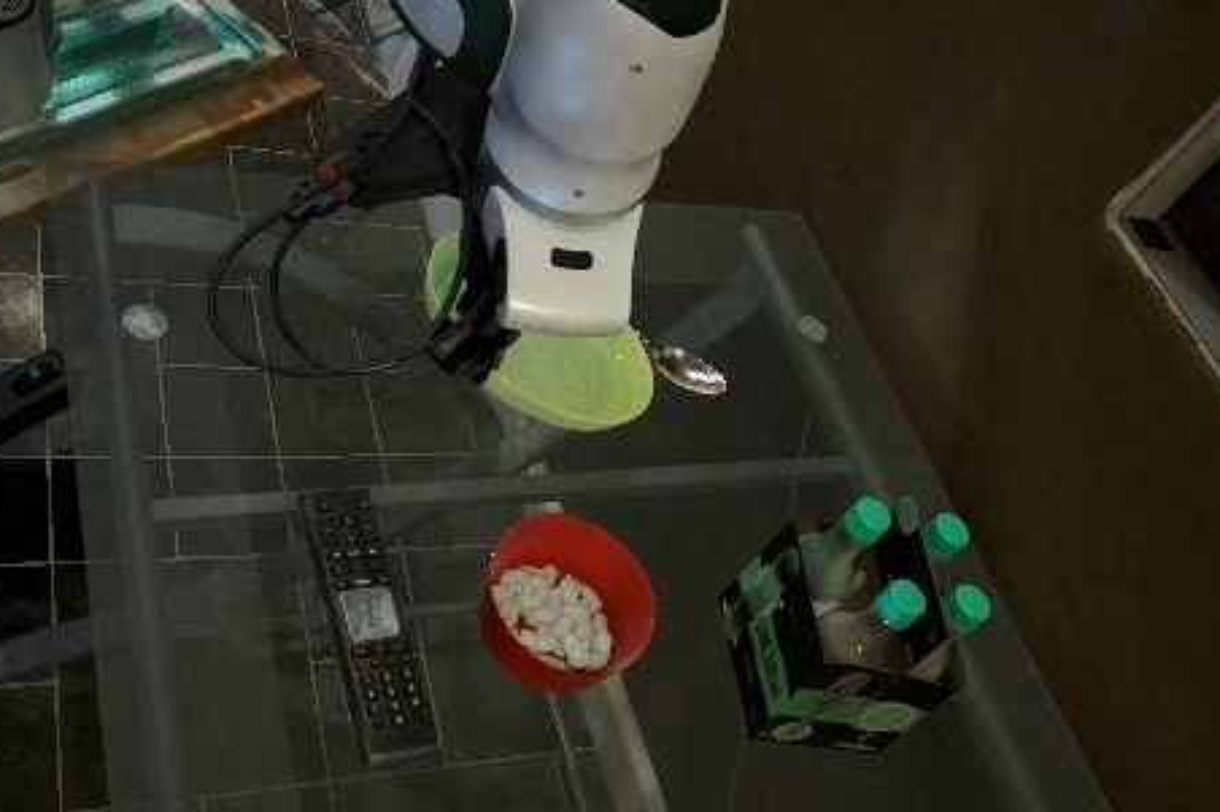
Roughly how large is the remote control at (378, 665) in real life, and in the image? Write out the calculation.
True size ≈ 18.6 cm
Opposite edges: (334, 491), (404, 768)
Size in pixels = √((404 − 334)² + (768 − 491)²) = 286 px
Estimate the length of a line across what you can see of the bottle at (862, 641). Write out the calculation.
True size ≈ 3.8 cm
Opposite edges: (850, 612), (874, 668)
Size in pixels = √((874 − 850)² + (668 − 612)²) = 61 px
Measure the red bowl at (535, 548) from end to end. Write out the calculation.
True size ≈ 12.0 cm
Opposite edges: (539, 690), (595, 523)
Size in pixels = √((595 − 539)² + (690 − 523)²) = 176 px
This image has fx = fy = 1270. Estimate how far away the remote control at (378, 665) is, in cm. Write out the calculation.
Distance = focal length × true size ÷ size in pixels = 1270 × 18.6 ÷ 286 = 82.6 cm
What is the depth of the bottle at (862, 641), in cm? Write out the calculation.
Distance = focal length × true size ÷ size in pixels = 1270 × 3.8 ÷ 61 = 79.1 cm
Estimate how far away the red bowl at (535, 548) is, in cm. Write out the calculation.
Distance = focal length × true size ÷ size in pixels = 1270 × 12.0 ÷ 176 = 86.6 cm
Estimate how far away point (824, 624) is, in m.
0.826
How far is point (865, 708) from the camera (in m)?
0.851
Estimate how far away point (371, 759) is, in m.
0.738
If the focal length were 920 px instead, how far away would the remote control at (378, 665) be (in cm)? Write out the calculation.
Distance = focal length × true size ÷ size in pixels = 920 × 18.6 ÷ 286 = 59.8 cm
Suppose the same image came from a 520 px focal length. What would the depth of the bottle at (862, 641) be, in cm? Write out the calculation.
Distance = focal length × true size ÷ size in pixels = 520 × 3.8 ÷ 61 = 32.4 cm
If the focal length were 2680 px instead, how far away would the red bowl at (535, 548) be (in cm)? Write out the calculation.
Distance = focal length × true size ÷ size in pixels = 2680 × 12.0 ÷ 176 = 182.7 cm
